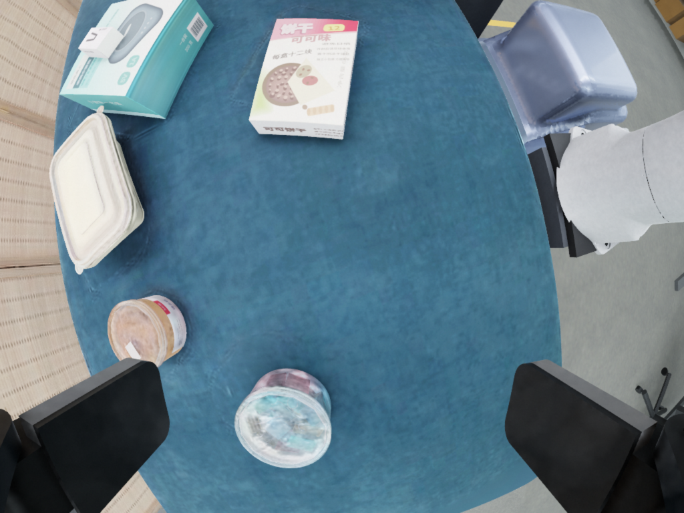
Question: Tell me the distance from the camera to the lidded food container at pixel (x=138, y=220).
Answer: About 30.4 centimeters

Question: What's the depth of the spot at pixel (x=165, y=13) in this frame?
Answer: About 23.4 centimeters

Question: Now find how far the small white box at pixel (x=106, y=38) is from the lidded food container at pixel (x=138, y=220).
Answer: About 24.8 centimeters

Question: is the snack box at pixel (x=311, y=64) nearer to camera compared to the spot at pixel (x=580, y=109)
Yes or no?
Answer: Yes

Question: I want to know how far the orange-brown jar at pixel (x=172, y=315) is from the camera.
Answer: About 30.0 centimeters

Question: How far back from the lens is the spot at pixel (x=670, y=198)?
Answer: About 15.1 centimeters

Question: Let me know the depth of the small white box at pixel (x=106, y=38).
Answer: About 21.1 centimeters

Question: Going by depth from the camera, is the spot at pixel (x=628, y=234) the nearer one relative to the spot at pixel (x=522, y=85)? Yes or no?
Answer: Yes

